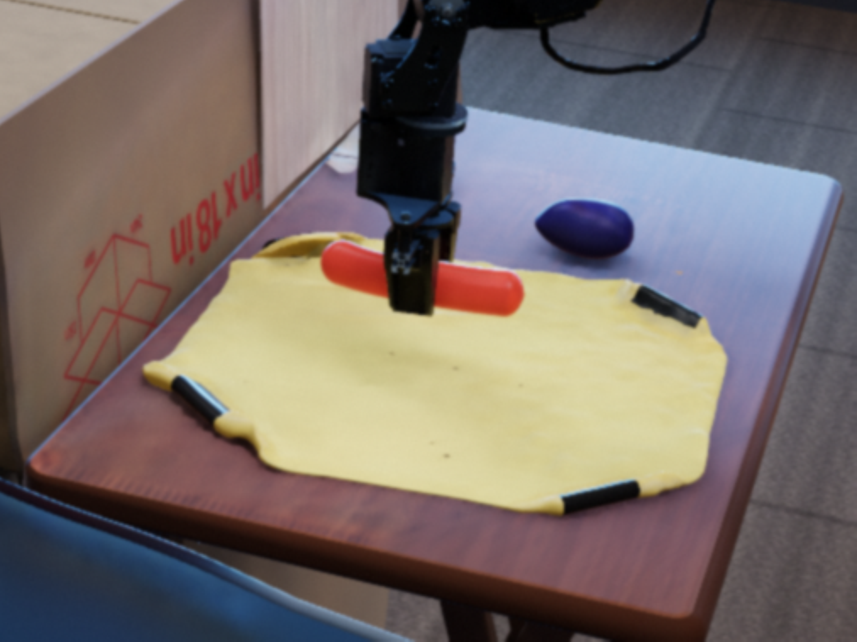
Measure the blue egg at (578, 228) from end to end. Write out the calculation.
Physical span: about 6.1 cm
Endpoints: (537, 228), (635, 228)
Span in pixels = 635 - 537 = 98 px
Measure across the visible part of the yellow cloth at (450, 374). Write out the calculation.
Physical span: about 29.4 cm
Endpoints: (190, 330), (712, 420)
Span in pixels = sqrt((712 - 190)^2 + (420 - 330)^2) = 530 px
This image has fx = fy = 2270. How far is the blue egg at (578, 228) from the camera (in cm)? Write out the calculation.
Depth = focal length * physical span / span in pixels = 2270 * 6.1 / 98 = 141.3 cm
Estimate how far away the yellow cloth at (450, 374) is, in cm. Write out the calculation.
Depth = focal length * physical span / span in pixels = 2270 * 29.4 / 530 = 125.9 cm
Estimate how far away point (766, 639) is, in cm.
250.7
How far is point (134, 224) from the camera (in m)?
1.263
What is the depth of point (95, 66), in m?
1.207
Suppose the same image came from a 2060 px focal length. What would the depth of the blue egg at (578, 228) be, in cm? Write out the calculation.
Depth = focal length * physical span / span in pixels = 2060 * 6.1 / 98 = 128.2 cm
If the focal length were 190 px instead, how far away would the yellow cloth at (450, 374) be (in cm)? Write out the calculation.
Depth = focal length * physical span / span in pixels = 190 * 29.4 / 530 = 10.5 cm
